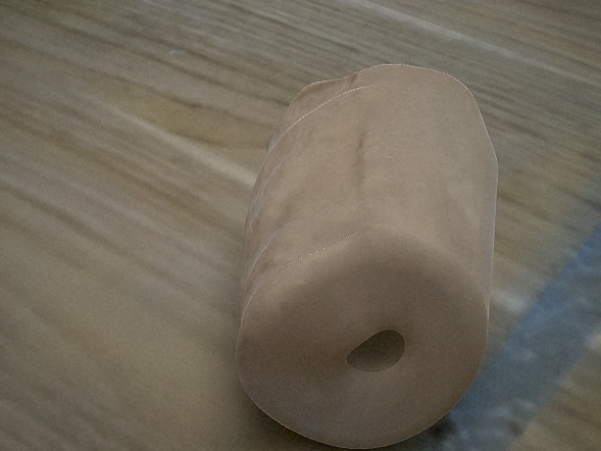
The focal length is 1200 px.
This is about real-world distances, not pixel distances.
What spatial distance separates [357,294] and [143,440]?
7.1 cm

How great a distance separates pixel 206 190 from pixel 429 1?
0.14m

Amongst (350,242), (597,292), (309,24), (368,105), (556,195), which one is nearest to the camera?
(350,242)

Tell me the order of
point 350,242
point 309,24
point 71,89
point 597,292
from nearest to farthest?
point 350,242 < point 597,292 < point 71,89 < point 309,24

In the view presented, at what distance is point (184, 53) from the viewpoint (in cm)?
42.3

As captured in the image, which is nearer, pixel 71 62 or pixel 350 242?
pixel 350 242

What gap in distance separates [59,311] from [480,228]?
120 millimetres

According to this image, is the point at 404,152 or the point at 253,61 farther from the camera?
the point at 253,61

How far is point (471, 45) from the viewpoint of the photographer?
426mm

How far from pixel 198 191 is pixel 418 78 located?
93 mm

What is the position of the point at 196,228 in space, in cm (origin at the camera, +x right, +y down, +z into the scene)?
(-3.1, 0.1, 35.3)

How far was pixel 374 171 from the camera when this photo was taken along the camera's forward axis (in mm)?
275

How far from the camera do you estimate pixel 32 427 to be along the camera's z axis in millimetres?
297

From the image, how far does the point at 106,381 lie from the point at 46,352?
0.02 m

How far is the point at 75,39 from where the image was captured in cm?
43.0

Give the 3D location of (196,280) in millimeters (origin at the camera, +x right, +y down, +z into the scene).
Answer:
(-29, 16, 336)

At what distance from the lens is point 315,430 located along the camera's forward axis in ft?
0.94

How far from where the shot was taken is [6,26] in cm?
43.7

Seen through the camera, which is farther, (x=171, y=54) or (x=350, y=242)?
(x=171, y=54)

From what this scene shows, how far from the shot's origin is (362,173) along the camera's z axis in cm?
27.6

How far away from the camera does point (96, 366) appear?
313 mm

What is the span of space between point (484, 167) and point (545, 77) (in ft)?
0.42

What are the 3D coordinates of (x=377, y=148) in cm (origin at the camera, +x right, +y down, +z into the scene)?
(1.8, -1.8, 28.0)
